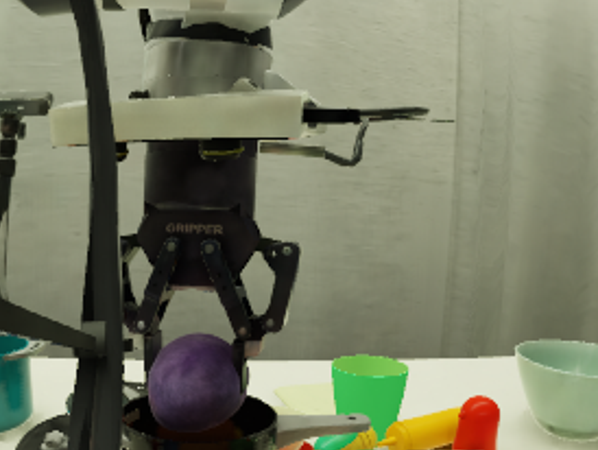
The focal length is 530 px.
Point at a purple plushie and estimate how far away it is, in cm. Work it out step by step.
Position in the image: (201, 400)
Edges: (177, 338), (208, 428)
Apparent size = sqrt((208 - 177)^2 + (428 - 338)^2) = 95 px
Physical size ≈ 6.2 cm
Depth = focal length * physical size / apparent size = 530 * 6.2 / 95 = 34.6 cm
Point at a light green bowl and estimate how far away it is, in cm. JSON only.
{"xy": [568, 385], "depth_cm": 49.0}
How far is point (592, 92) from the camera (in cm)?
112.8
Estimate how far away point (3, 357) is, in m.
0.46
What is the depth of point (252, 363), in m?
0.80
